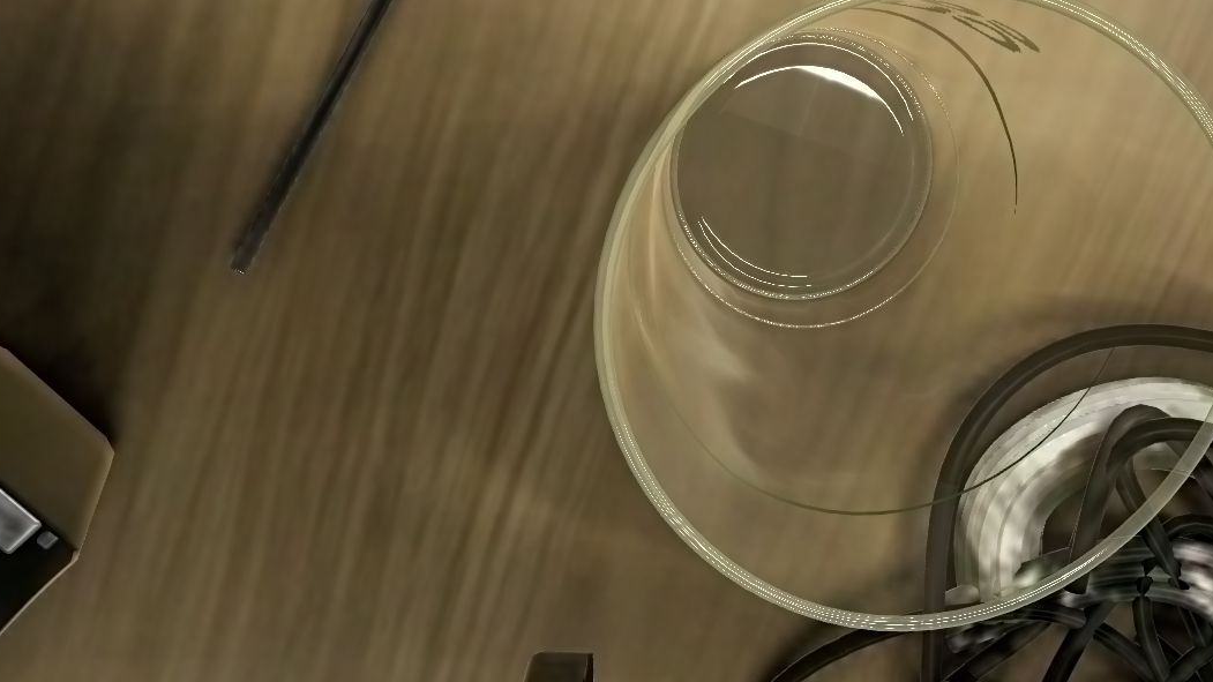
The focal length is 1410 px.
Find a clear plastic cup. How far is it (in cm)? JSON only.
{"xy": [908, 193], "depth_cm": 30.1}
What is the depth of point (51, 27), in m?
0.270
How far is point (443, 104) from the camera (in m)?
0.284
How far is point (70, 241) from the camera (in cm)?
28.5
